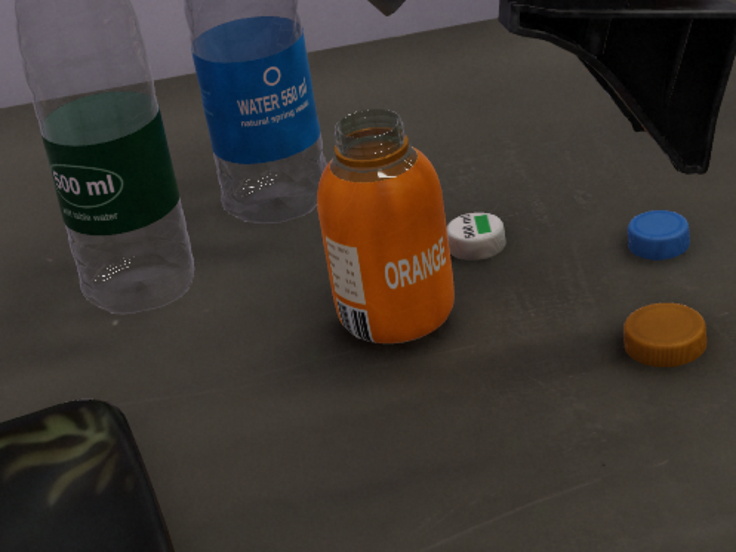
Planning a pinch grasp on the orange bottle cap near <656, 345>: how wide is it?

about 39 millimetres

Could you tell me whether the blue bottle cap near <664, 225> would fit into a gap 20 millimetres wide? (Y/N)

N

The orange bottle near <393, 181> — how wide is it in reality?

about 61 millimetres

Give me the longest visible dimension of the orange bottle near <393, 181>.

about 117 millimetres

